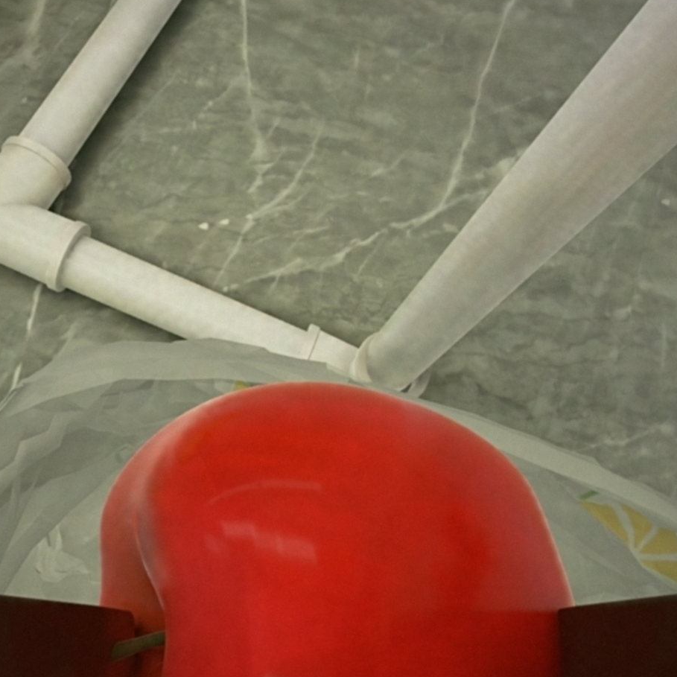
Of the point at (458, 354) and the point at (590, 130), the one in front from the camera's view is the point at (590, 130).
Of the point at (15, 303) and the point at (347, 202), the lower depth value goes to the point at (15, 303).
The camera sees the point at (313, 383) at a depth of 12.9 centimeters.
